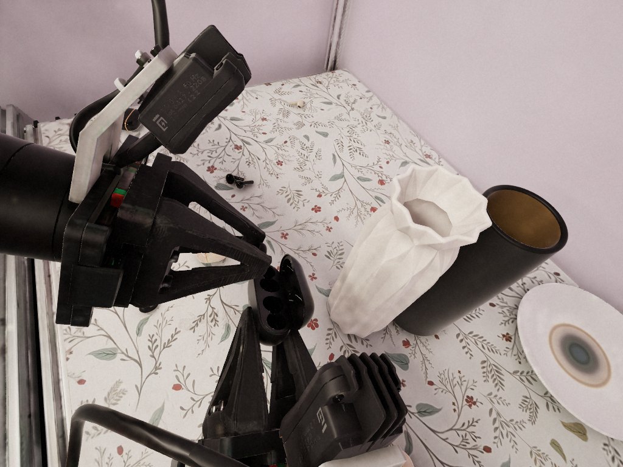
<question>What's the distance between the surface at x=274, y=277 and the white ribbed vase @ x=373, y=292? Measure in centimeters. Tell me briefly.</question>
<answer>Around 9.8 centimeters, point to point.</answer>
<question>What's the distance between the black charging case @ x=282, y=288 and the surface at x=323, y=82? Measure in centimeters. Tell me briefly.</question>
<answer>Around 66.5 centimeters, point to point.</answer>
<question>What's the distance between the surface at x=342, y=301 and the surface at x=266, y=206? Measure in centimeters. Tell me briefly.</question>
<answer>Around 22.9 centimeters, point to point.</answer>
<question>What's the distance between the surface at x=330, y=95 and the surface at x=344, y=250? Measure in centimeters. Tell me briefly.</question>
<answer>Around 44.0 centimeters, point to point.</answer>
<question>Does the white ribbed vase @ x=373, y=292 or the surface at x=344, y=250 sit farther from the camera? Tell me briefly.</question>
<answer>Farther: the surface at x=344, y=250</answer>
